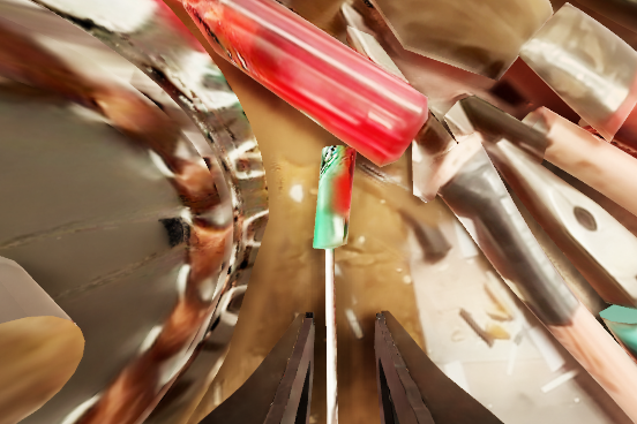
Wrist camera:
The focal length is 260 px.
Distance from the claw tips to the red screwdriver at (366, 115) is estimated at 7.2 centimeters.
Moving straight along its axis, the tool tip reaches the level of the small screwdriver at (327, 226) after 0.5 centimeters.
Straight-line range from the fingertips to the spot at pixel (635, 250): 10.8 centimeters.
